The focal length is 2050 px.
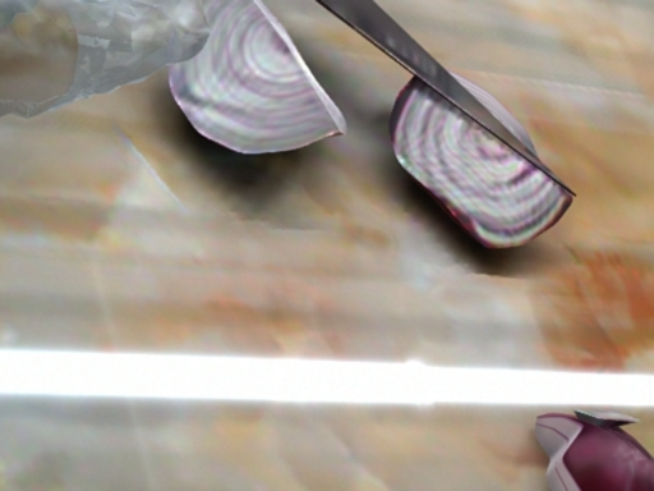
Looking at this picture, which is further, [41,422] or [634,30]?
[634,30]

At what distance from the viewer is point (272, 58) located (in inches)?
31.27

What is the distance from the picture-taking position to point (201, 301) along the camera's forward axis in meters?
0.750

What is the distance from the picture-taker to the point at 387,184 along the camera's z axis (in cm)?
84.5

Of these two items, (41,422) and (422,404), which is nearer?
(41,422)

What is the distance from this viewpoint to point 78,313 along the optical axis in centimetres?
71.5

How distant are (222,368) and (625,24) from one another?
1.199ft

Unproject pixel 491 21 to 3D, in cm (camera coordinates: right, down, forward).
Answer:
(7.6, -10.4, 95.2)

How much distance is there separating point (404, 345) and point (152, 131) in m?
0.128

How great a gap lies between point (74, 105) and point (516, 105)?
9.32 inches

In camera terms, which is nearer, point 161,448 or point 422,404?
point 161,448

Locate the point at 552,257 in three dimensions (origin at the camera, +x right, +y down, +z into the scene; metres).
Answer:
(0.096, 0.005, 0.876)

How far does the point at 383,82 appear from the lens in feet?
2.894

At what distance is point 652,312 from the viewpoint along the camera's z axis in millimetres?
892

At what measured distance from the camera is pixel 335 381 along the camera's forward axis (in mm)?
764

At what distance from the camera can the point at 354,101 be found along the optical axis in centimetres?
86.4

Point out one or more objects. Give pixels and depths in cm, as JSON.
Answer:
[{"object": "kitchen knife", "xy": [386, 33], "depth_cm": 85.0}]

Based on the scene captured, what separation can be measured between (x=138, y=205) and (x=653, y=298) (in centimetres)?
25.6
